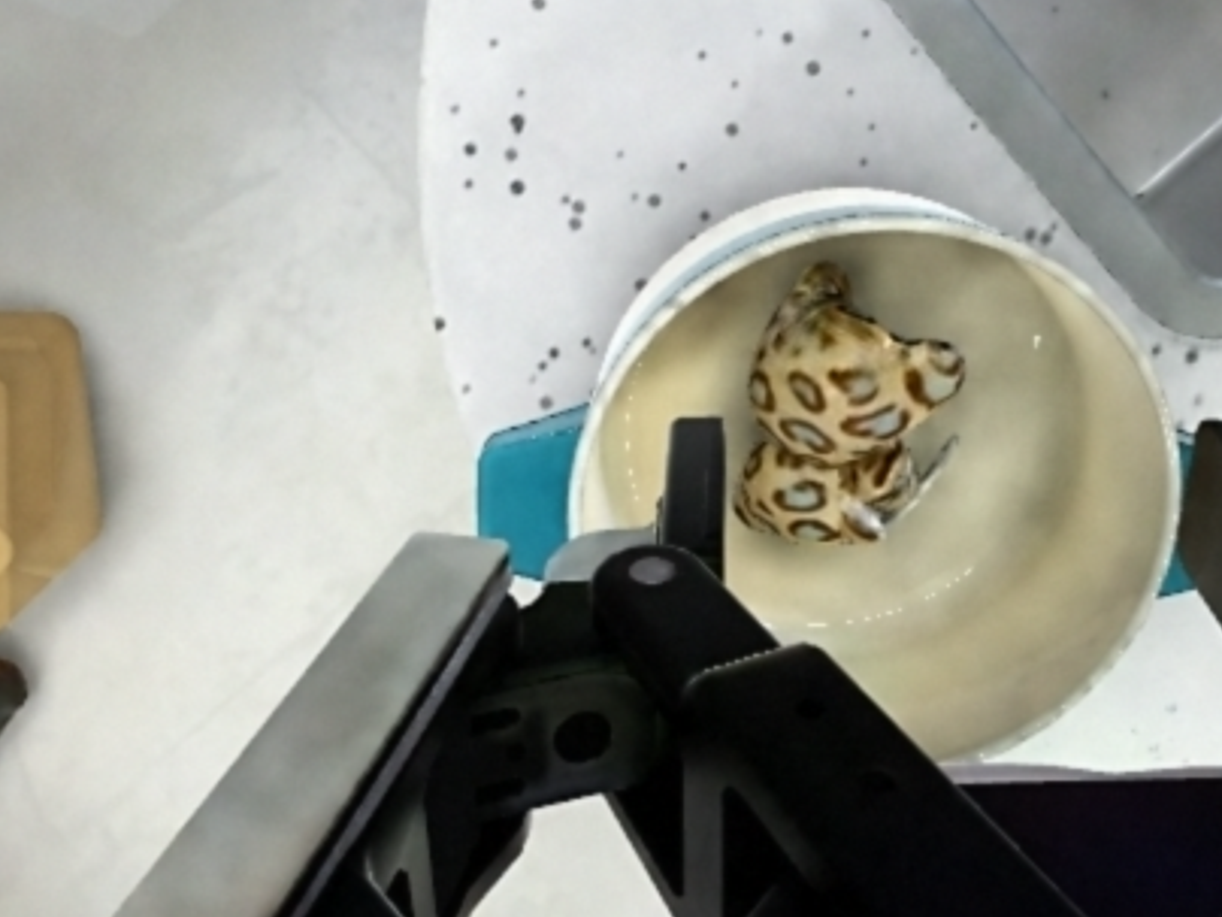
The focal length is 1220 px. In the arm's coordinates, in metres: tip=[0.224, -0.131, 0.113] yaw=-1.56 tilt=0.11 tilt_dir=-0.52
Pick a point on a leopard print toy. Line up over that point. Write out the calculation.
Leopard print toy: at (836, 358)
Going straight down, the gripper lands at: (834, 282)
Offset right in the picture ≈ -0.003 m
Offset up in the picture ≈ -0.010 m
Picture right, in the arm's axes = (cos(yaw), sin(yaw)) = (cos(-1.56), sin(-1.56)) = (0.011, -1.000)
Picture up, in the arm's axes = (-sin(yaw), cos(yaw)) = (1.000, 0.011)
Move = offset right * picture right + offset up * picture up = -0.003 * (0.011, -1.000) + (-0.010) * (1.000, 0.011) = (-0.010, 0.003) m
Goal = tip + move = (0.224, -0.131) + (-0.010, 0.003) = (0.214, -0.128) m
Length of the move = sqrt((-0.010)^2 + 0.003^2) = 0.010 m
Lined up to begin with (within 0.02 m)? 0.010 < 0.02, so yes
